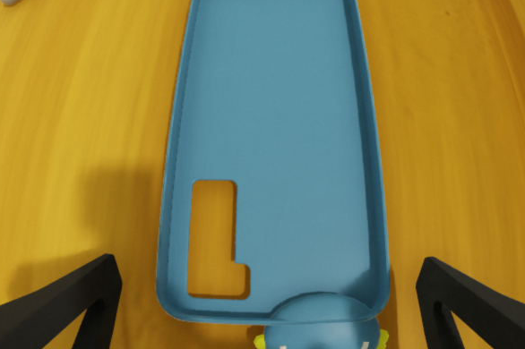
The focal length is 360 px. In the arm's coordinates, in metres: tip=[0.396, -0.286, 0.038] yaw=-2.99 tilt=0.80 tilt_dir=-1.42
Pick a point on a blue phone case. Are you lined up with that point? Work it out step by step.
Blue phone case: at (288, 21)
Where the gripper would land if lowered vertically: (269, 277)
Offset right in the picture ≈ 0.008 m
Offset up in the picture ≈ 0.114 m
Picture right, in the arm's axes = (cos(yaw), sin(yaw)) = (cos(-2.99), sin(-2.99)) = (-0.989, -0.151)
Picture up, in the arm's axes = (-sin(yaw), cos(yaw)) = (0.151, -0.989)
Move = offset right · picture right + offset up · picture up = 0.008 · (-0.989, -0.151) + 0.114 · (0.151, -0.989) = (0.009, -0.114) m
Goal = tip + move = (0.396, -0.286) + (0.009, -0.114) = (0.405, -0.400) m
Distance to move = √(0.009² + (-0.114)²) = 0.114 m
Lined up (within 0.02 m)? 0.114 ≥ 0.02, so no
